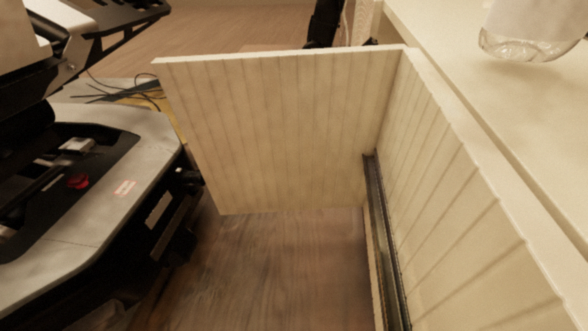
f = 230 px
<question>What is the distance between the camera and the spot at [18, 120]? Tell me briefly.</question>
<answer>Its depth is about 32.4 centimeters.</answer>
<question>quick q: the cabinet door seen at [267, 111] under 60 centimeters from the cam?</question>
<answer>Yes</answer>
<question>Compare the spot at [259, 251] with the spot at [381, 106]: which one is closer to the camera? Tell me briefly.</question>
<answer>That's the spot at [381, 106].</answer>
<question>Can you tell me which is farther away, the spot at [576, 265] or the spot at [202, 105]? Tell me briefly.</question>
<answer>It would be the spot at [202, 105].</answer>
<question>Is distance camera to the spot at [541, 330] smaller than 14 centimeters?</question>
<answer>Yes</answer>
